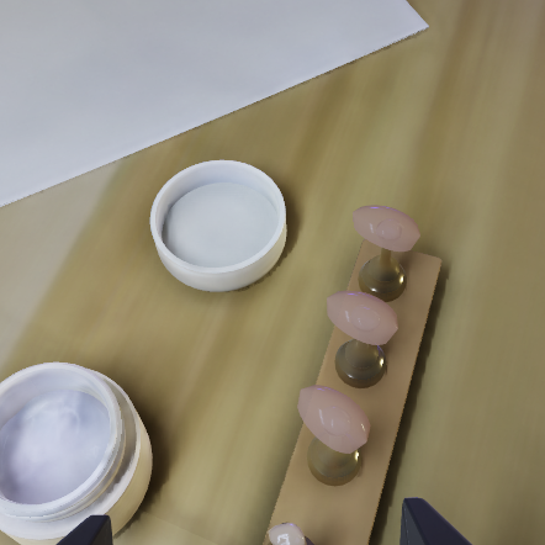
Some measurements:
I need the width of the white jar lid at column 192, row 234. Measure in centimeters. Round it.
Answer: about 3 cm
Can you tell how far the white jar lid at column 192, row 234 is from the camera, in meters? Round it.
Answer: about 0.20 m
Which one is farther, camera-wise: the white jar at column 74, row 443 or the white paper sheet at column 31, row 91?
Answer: the white paper sheet
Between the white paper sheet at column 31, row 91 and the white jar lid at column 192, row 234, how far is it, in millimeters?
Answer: about 69 mm
